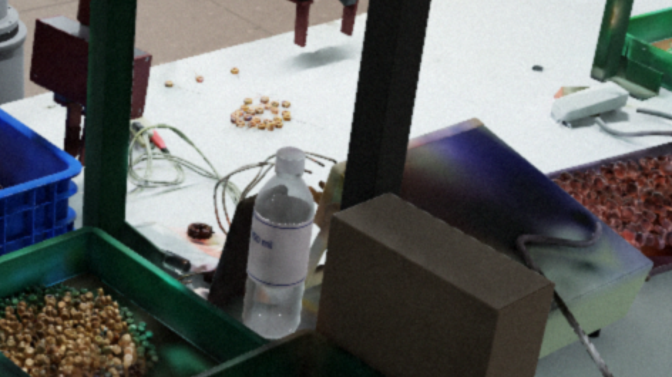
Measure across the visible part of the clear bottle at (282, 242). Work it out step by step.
Real span ≈ 6.5 cm
Opposite edges: (250, 238), (310, 246)
Span in the image = √((310 − 250)² + (246 − 238)²) = 61 px
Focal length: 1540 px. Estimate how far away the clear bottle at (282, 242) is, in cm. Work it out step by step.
Depth = focal length × real span ÷ span in the image = 1540 × 6.5 ÷ 61 = 164.1 cm
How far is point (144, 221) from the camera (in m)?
1.94
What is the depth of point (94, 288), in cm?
177.7
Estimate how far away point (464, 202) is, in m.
1.73
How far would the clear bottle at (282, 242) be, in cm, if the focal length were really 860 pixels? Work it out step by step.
Depth = focal length × real span ÷ span in the image = 860 × 6.5 ÷ 61 = 91.6 cm
